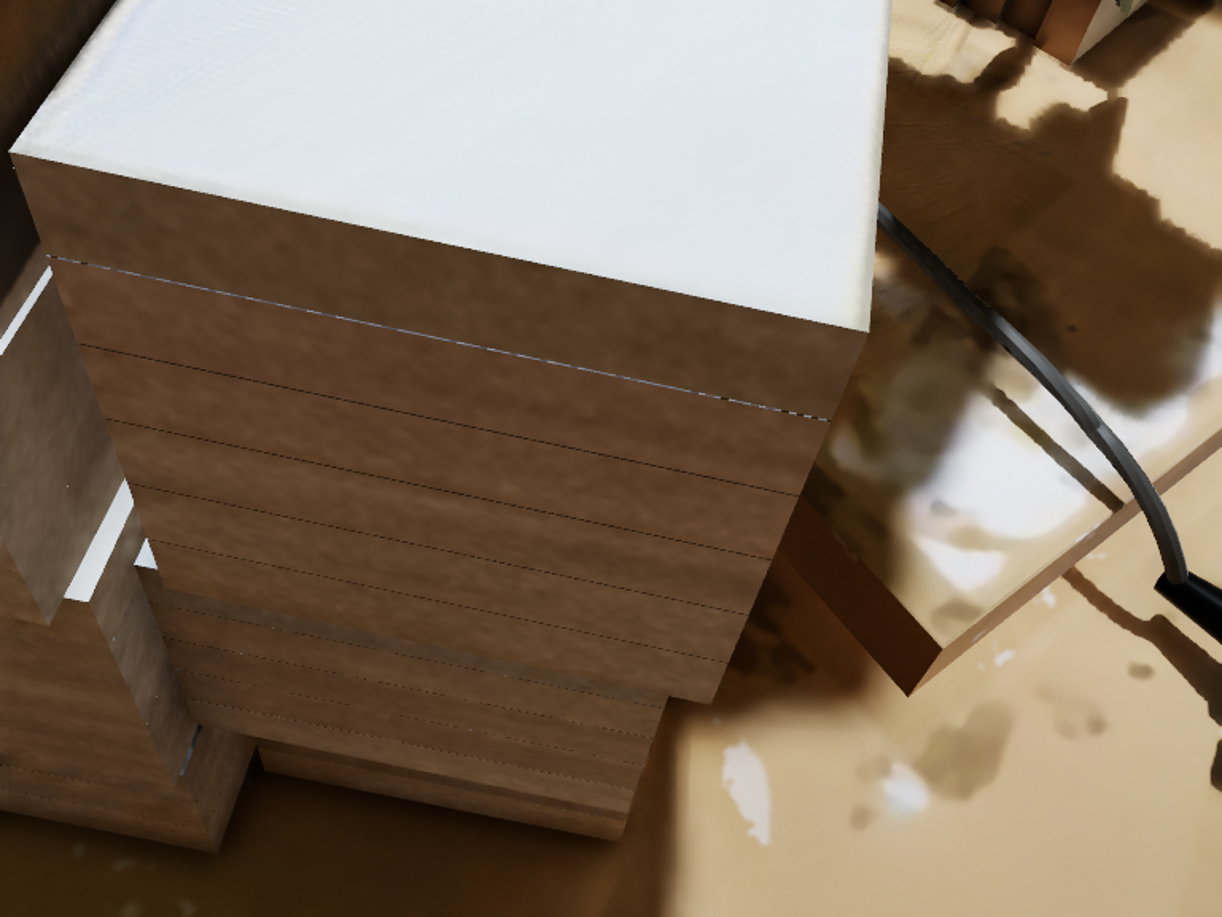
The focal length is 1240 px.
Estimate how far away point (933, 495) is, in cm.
39.8
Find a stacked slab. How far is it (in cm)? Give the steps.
Location: (400, 500)
Edges: (114, 450), (760, 587)
Size in the image = √((760 - 114)² + (587 - 450)²) = 660 px
Real size ≈ 10.4 cm
Distance = focal length × real size / size in the image = 1240 × 10.4 / 660 = 19.5 cm
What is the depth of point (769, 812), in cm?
36.7
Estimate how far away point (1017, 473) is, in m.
0.41
